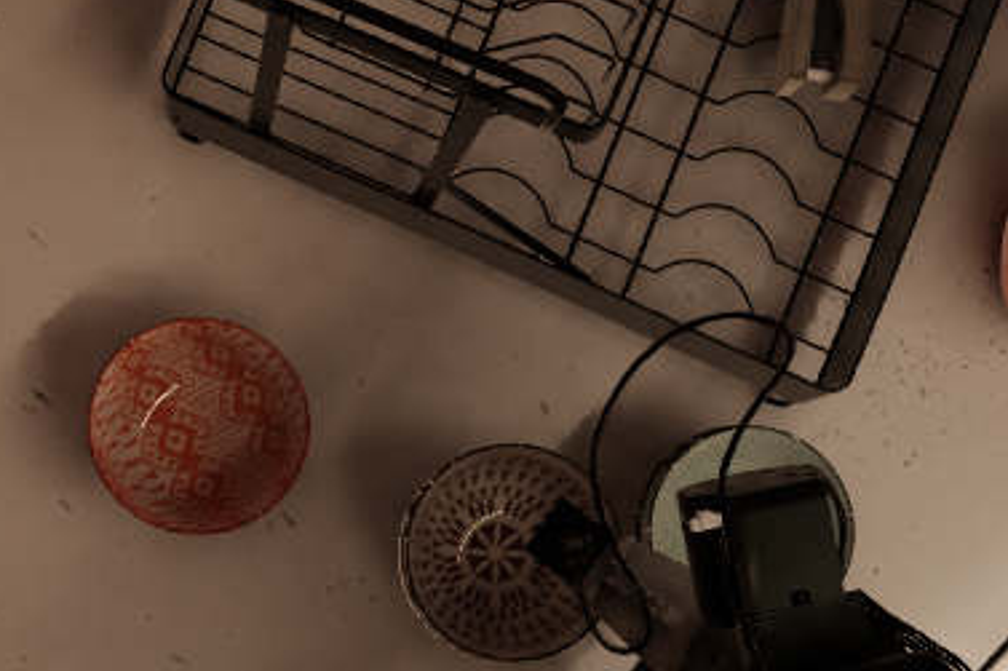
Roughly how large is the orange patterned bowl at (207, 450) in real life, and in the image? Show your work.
True size ~ 11.8 cm
Edges: (85, 426), (309, 426)
Size in the image = 309 - 85 = 224 px
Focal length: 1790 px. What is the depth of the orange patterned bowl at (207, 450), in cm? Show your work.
Distance = focal length * true size / size in the image = 1790 * 11.8 / 224 = 94.3 cm
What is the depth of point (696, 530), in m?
0.716
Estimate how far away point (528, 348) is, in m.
1.018
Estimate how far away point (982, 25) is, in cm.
98.7
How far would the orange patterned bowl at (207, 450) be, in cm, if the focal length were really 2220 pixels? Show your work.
Distance = focal length * true size / size in the image = 2220 * 11.8 / 224 = 116.9 cm
